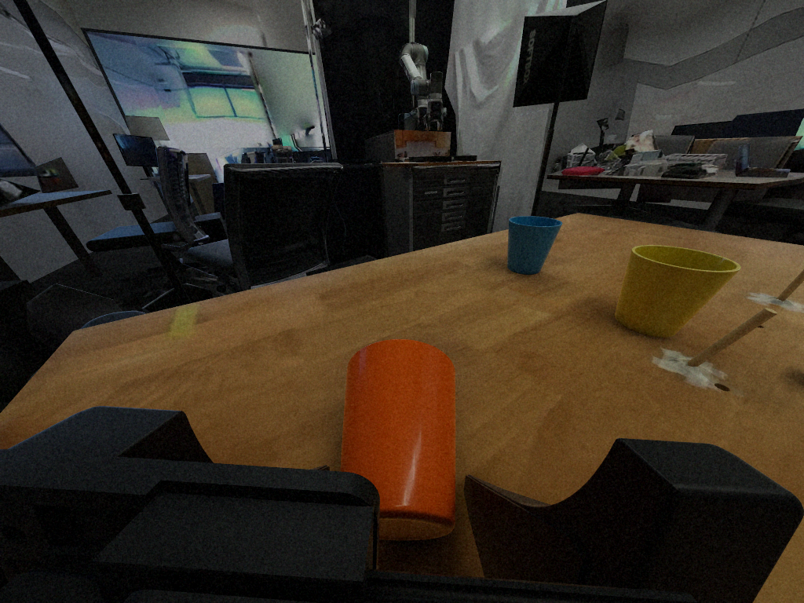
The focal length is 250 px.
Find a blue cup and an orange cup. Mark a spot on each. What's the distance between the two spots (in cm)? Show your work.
Blue cup: at (528, 230), depth ≈ 37.4 cm
Orange cup: at (396, 395), depth ≈ 13.0 cm
Offset in the image plane ≈ 24.9 cm
Depth offset = 37.4 - 13.0 = 24.4 cm
Straight-line distance = sqrt(offset in the image plane^2 + depth offset^2) = sqrt(24.9^2 + 24.4^2) = 34.9 cm
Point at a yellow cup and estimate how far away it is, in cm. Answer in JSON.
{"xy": [674, 279], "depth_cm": 23.2}
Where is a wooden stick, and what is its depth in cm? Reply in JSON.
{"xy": [780, 303], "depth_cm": 31.8}
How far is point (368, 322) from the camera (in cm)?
30.6
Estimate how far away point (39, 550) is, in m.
0.035
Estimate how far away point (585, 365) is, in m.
0.236
